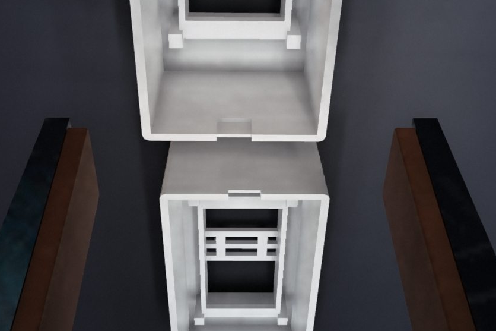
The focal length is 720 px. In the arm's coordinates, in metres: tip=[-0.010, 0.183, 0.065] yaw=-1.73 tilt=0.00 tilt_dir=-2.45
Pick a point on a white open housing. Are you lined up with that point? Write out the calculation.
White open housing: at (221, 85)
Where the gripper would land: (239, 37)
Error right in the image ≈ -0.003 m
Error up in the image ≈ -0.013 m
Image right, in the arm's axes = (cos(yaw), sin(yaw)) = (cos(-1.73), sin(-1.73)) = (-0.159, -0.987)
Image up, in the arm's axes = (-sin(yaw), cos(yaw)) = (0.987, -0.159)
Move = error right × image right + error up × image up = -0.003 × (-0.159, -0.987) + (-0.013) × (0.987, -0.159) = (-0.012, 0.005) m
New position = tip + move = (-0.010, 0.183) + (-0.012, 0.005) = (-0.022, 0.188) m
Length of the move = √((-0.012)² + 0.005²) = 0.013 m
Lined up (within 0.02 m)? 0.013 < 0.02, so yes
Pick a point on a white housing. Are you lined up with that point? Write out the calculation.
White housing: at (267, 167)
Where the gripper would land: (239, 37)
Error right in the image ≈ 0.007 m
Error up in the image ≈ -0.029 m
Image right, in the arm's axes = (cos(yaw), sin(yaw)) = (cos(-1.73), sin(-1.73)) = (-0.159, -0.987)
Image up, in the arm's axes = (-sin(yaw), cos(yaw)) = (0.987, -0.159)
Move = error right × image right + error up × image up = 0.007 × (-0.159, -0.987) + (-0.029) × (0.987, -0.159) = (-0.030, -0.002) m
New position = tip + move = (-0.010, 0.183) + (-0.030, -0.002) = (-0.040, 0.181) m
Length of the move = √((-0.030)² + (-0.002)²) = 0.030 m
Lined up (within 0.02 m)? 0.030 ≥ 0.02, so no
